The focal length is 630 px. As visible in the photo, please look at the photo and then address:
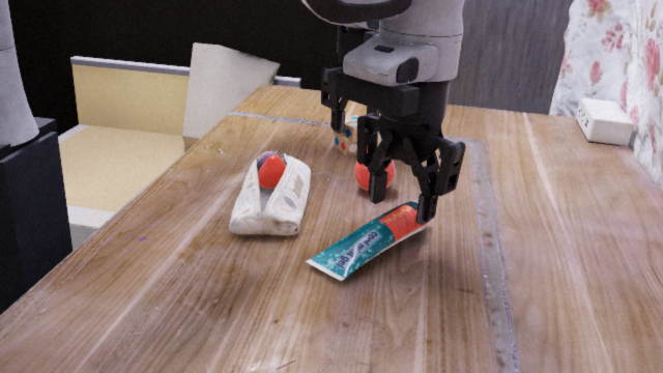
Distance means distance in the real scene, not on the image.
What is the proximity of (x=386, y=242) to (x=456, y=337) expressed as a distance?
0.151 metres

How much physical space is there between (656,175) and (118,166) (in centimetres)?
186.7

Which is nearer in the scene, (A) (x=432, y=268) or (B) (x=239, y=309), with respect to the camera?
(B) (x=239, y=309)

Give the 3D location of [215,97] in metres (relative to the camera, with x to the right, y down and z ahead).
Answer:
(-0.447, -0.343, 2.421)

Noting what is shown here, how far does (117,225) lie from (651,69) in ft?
2.583

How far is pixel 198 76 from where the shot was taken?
2.436 meters

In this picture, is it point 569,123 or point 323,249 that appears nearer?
point 323,249

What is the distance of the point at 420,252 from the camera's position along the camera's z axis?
0.740 metres

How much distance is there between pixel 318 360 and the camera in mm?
555

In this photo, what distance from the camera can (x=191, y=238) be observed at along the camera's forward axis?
2.423 feet

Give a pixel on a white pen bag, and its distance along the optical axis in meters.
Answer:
(265, 216), 0.744 meters

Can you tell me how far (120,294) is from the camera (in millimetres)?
628

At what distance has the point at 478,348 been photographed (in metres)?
0.582

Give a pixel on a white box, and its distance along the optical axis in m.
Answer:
[604, 128], 1.121 m

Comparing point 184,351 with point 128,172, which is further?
point 128,172

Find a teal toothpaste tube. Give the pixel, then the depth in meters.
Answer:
(403, 217), 0.741 meters

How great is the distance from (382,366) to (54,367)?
0.280 meters

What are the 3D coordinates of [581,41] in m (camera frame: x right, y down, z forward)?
(0.517, -0.299, 1.292)

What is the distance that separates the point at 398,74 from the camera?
0.605 meters

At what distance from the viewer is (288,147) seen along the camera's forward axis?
1030 mm
